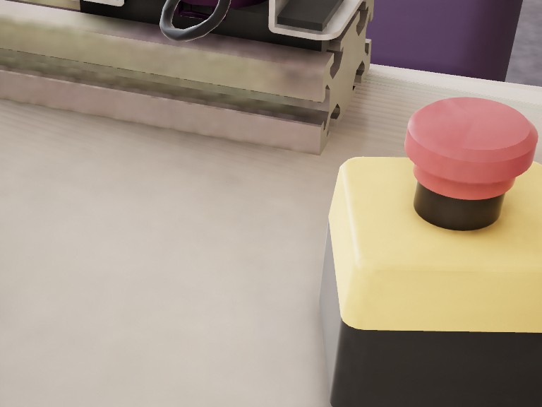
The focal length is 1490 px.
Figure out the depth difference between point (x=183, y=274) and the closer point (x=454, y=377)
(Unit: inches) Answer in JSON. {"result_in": 3.0}
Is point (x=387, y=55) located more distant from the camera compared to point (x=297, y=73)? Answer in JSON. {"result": true}
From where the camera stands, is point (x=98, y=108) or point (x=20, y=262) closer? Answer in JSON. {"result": "point (x=20, y=262)"}
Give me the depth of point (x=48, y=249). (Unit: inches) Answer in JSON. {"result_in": 21.3}
